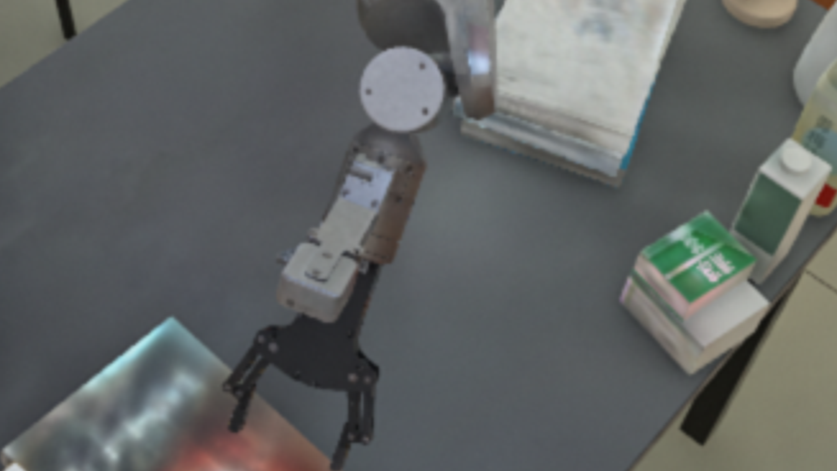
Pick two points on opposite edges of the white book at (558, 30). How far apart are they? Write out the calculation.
Actual size ≈ 15.3 cm
Edge pixels: (501, 12), (657, 62)
Size in pixels = √((657 − 501)² + (62 − 12)²) = 164 px
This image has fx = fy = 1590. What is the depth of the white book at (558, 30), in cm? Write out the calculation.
Distance from the camera = focal length × actual size / size in pixels = 1590 × 15.3 / 164 = 148.3 cm
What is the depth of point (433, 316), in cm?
138.6
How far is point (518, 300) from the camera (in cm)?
140.4
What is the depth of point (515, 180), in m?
1.491
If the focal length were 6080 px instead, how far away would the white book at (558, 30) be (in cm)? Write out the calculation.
Distance from the camera = focal length × actual size / size in pixels = 6080 × 15.3 / 164 = 567.2 cm
